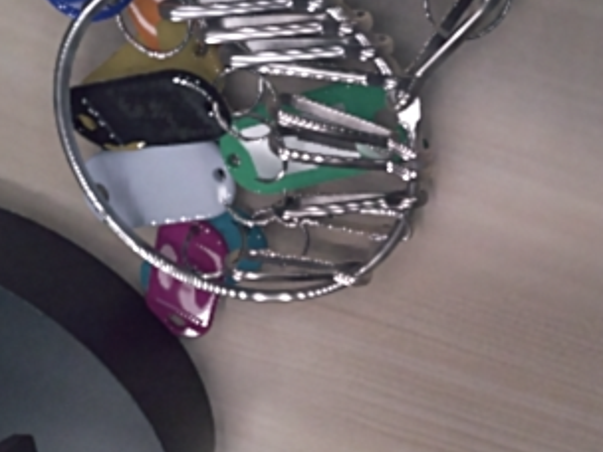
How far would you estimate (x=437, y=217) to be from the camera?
176 millimetres

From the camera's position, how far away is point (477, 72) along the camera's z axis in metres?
0.156

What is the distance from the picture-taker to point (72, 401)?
0.257 meters

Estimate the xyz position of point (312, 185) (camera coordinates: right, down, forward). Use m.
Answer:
(0.003, -0.010, 0.183)

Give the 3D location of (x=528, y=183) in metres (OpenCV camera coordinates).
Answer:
(0.052, -0.010, 0.164)

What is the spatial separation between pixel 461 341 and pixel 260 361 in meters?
0.063

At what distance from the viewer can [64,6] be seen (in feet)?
0.521

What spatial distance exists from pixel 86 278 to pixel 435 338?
0.101 m

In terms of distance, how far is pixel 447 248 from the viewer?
18.0 centimetres

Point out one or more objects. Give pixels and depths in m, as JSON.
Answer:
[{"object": "metal key ring", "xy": [143, 119], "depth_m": 0.180}]

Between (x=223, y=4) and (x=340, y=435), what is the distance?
138 mm

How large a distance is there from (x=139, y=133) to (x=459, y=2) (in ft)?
0.274

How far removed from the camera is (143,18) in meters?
0.167

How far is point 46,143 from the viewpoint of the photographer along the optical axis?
20.4cm

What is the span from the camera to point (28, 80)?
0.195 meters
